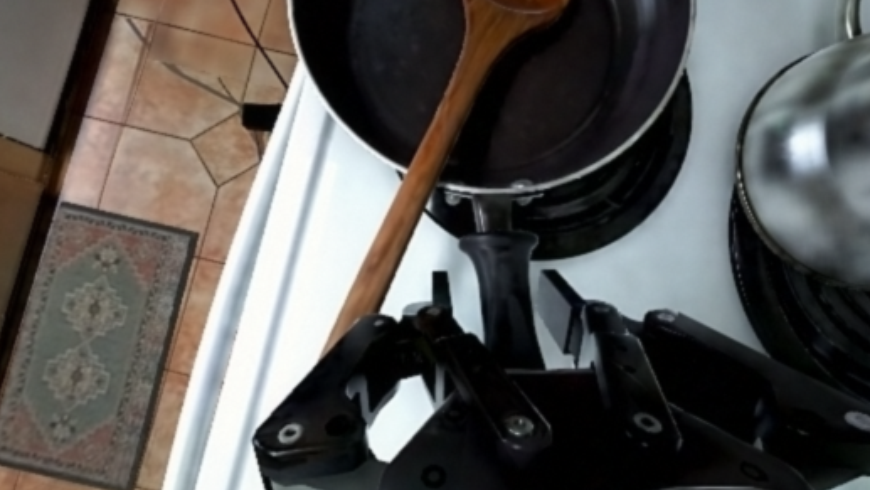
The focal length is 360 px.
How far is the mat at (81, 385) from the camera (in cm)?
107.7
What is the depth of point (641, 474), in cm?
6.9
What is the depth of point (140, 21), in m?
1.178
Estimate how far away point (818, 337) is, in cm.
24.3
